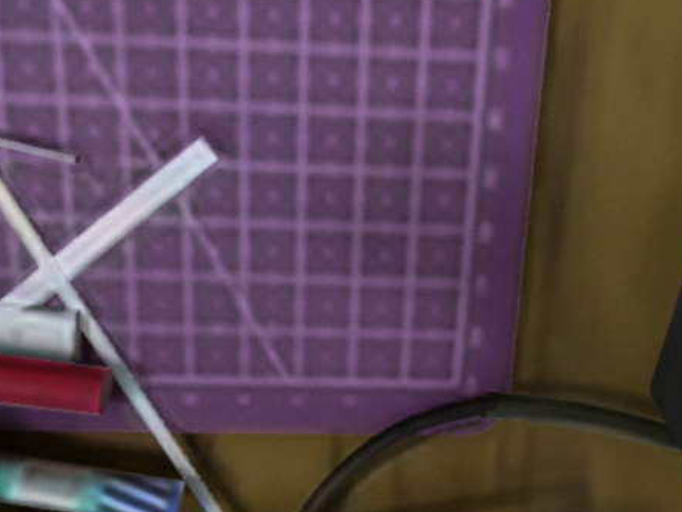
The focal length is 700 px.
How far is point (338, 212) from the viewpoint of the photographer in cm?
12.3

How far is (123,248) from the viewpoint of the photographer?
0.124 m

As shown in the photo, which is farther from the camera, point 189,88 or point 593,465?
point 593,465

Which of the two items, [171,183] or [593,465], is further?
[593,465]

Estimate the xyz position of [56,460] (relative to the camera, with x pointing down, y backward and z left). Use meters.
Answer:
(0.040, -0.138, 0.056)

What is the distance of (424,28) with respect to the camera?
11.5cm

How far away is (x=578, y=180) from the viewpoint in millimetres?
126

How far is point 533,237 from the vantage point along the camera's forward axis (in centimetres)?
12.9

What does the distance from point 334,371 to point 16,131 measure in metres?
0.069

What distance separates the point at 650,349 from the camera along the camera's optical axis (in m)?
0.135

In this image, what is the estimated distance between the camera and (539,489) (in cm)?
14.3

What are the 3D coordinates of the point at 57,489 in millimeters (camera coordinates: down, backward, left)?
(42, -127, 51)

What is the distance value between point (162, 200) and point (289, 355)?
36 mm

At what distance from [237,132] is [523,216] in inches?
2.06

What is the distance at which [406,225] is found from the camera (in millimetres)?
124
